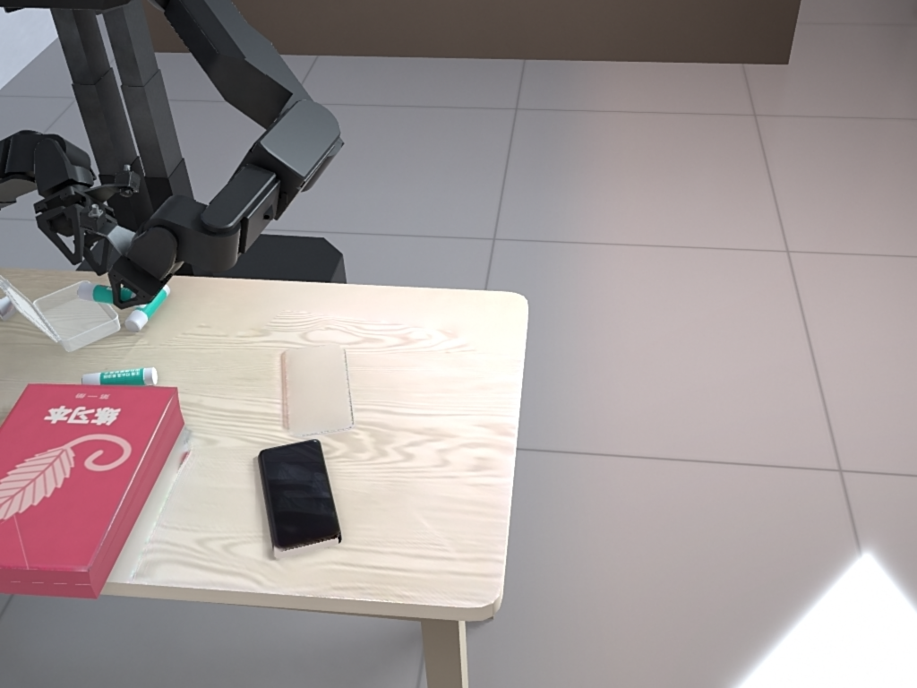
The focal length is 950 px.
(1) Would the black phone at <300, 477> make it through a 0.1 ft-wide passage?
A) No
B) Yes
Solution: A) No
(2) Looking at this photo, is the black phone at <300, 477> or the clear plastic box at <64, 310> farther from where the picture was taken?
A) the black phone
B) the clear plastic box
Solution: B) the clear plastic box
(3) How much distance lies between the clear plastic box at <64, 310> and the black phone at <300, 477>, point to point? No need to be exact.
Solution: 2 ft.
